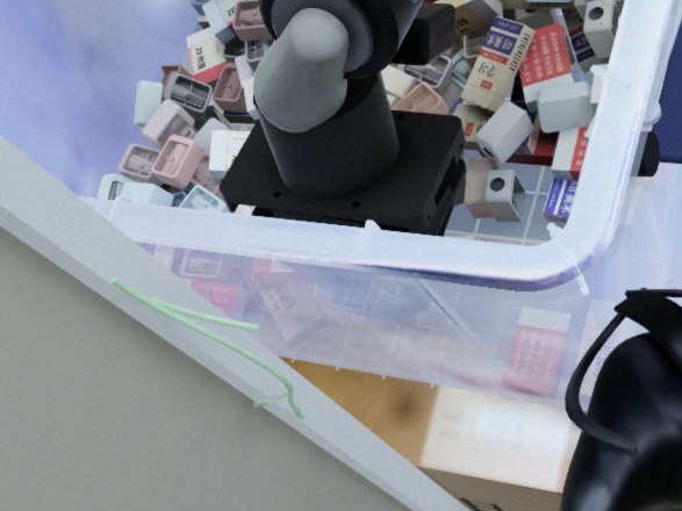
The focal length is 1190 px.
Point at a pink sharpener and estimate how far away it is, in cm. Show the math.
Location: (169, 119)
Edges: (153, 146), (182, 108)
Size in the image = sqrt((182 - 153)**2 + (146 - 108)**2) = 48 px
Physical size ~ 3.0 cm
Depth = focal length * physical size / size in the image = 1190 * 3.0 / 48 = 74.4 cm
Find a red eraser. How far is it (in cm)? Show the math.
Location: (555, 60)
Edges: (519, 73), (570, 62)
Size in the image = sqrt((570 - 519)**2 + (73 - 62)**2) = 52 px
Physical size ~ 2.8 cm
Depth = focal length * physical size / size in the image = 1190 * 2.8 / 52 = 64.1 cm
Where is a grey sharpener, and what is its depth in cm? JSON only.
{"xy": [499, 193], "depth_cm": 63.9}
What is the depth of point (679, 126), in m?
0.43
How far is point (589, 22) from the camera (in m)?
0.63
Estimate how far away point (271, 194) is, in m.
0.54
